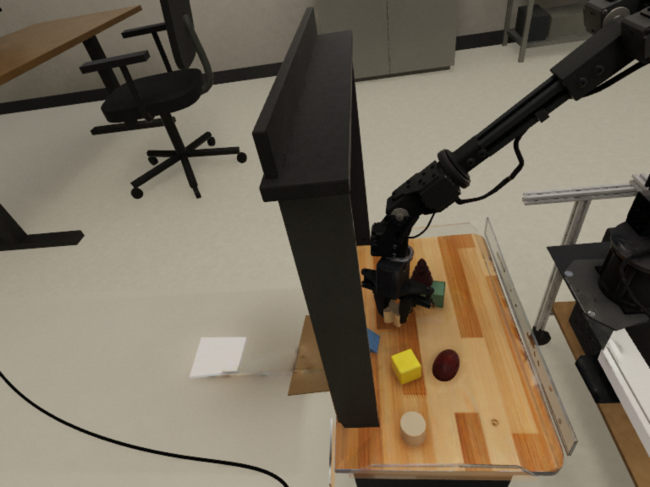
For a 0.02 m opening, is the yellow cube at (404, 363) narrow enough? Reply YES or NO.
NO
real length of the dark red egg at (448, 363)? Round it.
0.05 m
Give me the depth of the yellow cube at (404, 363). Round it.
0.51 m
What's the range from the camera to the dark red egg at (448, 363)? Round it.
0.51 m
